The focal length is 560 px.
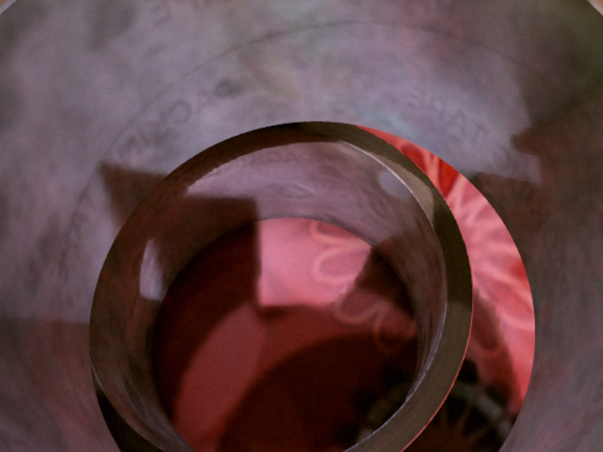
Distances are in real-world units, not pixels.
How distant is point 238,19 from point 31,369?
0.06 metres

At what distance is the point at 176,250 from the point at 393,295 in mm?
64

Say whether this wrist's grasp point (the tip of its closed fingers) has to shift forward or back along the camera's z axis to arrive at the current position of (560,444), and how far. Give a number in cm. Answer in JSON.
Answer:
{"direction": "back", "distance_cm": 2.4}

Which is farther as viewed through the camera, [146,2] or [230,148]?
[230,148]

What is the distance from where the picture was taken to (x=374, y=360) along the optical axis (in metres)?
0.16

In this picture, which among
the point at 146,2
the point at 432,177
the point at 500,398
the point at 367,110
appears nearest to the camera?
the point at 146,2

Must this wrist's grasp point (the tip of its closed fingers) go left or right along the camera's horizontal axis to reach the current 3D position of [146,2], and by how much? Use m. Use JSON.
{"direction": "left", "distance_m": 0.022}

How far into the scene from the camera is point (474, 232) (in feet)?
0.57

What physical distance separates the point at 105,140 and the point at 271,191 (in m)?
0.08

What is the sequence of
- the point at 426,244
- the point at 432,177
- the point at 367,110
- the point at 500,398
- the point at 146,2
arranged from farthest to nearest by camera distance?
the point at 432,177, the point at 500,398, the point at 426,244, the point at 367,110, the point at 146,2

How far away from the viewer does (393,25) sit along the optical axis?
0.288 ft

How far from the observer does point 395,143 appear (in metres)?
0.19

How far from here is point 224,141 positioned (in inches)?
5.43

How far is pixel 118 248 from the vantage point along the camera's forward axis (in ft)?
0.44

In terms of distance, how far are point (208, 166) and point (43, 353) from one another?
7.5 centimetres

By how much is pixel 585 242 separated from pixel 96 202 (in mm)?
75

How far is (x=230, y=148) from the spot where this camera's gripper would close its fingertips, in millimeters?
65

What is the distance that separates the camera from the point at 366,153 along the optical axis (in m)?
0.13

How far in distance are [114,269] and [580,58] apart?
10.8 centimetres

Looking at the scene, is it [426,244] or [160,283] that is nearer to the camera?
[426,244]

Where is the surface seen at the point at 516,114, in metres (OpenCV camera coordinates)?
(0.033, -0.017, 0.084)

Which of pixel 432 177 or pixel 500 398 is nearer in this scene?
pixel 500 398

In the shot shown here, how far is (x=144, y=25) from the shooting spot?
82 mm

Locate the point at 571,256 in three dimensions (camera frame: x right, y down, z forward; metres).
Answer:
(0.039, 0.004, 0.079)

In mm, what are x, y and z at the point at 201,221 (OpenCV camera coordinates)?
(-28, -1, 163)

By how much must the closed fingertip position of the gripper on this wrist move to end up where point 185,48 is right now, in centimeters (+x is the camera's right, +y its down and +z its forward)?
(-1.9, -2.5, 1.0)

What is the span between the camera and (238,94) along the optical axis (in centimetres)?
10.4
